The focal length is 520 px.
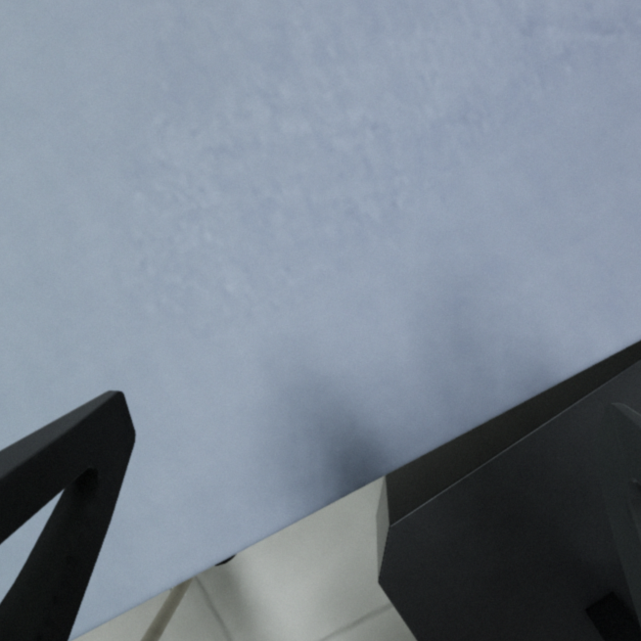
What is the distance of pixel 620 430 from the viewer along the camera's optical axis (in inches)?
3.79

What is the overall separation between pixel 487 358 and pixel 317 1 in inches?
7.52

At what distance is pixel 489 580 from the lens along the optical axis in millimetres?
773

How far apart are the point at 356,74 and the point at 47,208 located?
163 millimetres

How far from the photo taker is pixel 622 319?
23.8 centimetres

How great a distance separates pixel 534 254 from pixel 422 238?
0.181 feet

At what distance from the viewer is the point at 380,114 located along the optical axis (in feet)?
0.787

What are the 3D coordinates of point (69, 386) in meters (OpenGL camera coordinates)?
(-0.120, -0.031, -0.268)

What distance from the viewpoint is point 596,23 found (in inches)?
8.87

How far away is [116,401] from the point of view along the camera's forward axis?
0.109m

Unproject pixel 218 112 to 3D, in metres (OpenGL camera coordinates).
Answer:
(-0.048, 0.101, -0.247)

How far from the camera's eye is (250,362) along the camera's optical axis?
0.847 ft

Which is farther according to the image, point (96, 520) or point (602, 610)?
point (602, 610)

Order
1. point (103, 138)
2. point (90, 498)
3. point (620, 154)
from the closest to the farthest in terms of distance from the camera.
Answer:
point (90, 498) < point (620, 154) < point (103, 138)

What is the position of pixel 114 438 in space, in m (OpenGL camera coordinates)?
(-0.040, -0.023, -0.110)

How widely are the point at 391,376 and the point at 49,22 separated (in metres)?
0.238

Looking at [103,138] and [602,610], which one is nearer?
[103,138]

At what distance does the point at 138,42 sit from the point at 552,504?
0.775m

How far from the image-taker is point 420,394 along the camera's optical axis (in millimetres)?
252

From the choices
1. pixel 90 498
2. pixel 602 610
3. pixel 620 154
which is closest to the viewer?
pixel 90 498

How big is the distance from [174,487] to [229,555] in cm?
4.3

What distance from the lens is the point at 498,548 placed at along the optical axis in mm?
767
